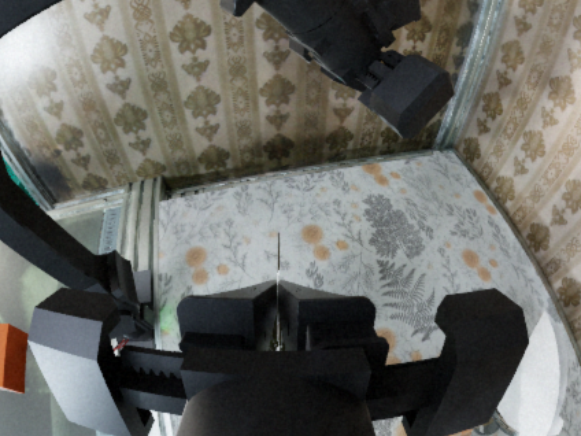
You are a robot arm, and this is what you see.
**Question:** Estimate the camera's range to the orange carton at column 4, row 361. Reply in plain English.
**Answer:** Roughly 27.0 cm.

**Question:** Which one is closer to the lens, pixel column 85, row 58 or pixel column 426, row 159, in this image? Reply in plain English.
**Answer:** Pixel column 85, row 58 is closer to the camera.

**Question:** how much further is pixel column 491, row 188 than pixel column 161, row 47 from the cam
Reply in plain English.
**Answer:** My estimate is 21.4 cm.

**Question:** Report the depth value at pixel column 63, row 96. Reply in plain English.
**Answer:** Somewhere near 38.2 cm.

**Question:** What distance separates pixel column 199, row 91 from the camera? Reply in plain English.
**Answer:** The camera is 47.1 cm from pixel column 199, row 91.

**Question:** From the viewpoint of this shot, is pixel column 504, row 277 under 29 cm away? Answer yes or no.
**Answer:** no

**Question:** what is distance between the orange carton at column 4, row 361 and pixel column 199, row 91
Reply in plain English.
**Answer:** I'd say 58.4 cm.

